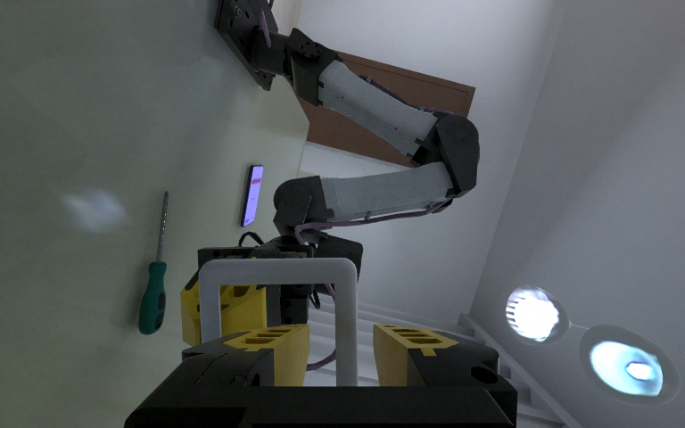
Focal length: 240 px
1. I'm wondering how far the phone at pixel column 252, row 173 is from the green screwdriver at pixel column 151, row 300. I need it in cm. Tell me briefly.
About 33.5 cm, straight-line.
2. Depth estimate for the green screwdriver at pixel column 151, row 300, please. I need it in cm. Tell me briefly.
Approximately 32.3 cm.
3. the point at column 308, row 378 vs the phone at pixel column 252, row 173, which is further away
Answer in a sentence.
The point at column 308, row 378 is the more distant one.
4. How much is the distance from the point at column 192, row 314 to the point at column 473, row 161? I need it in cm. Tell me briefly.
roughly 35.9 cm
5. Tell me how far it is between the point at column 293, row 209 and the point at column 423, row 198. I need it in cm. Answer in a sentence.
They're about 17.7 cm apart.
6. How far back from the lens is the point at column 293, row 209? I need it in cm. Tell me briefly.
Around 29.5 cm.
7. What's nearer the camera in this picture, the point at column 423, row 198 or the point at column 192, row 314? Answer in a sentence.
The point at column 192, row 314 is closest.
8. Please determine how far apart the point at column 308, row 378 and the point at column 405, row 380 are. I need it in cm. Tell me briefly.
About 156.2 cm, straight-line.
